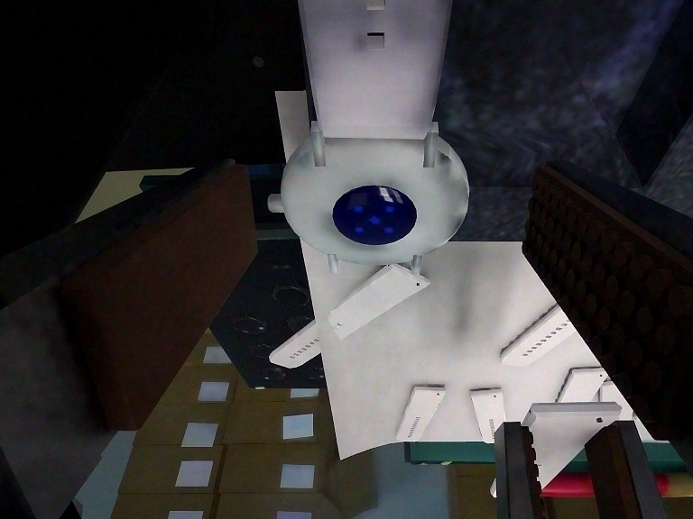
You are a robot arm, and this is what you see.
The scene depth at the loose white strap @ (x=390, y=284) is 19.0cm.
Along the camera's viewing axis, the white smartwatch @ (x=353, y=153) is 9.0cm out.
The camera is separated from pixel (x=309, y=361) by 69.4cm.
Pixel (x=174, y=36) appears at a camera distance of 40.0cm.
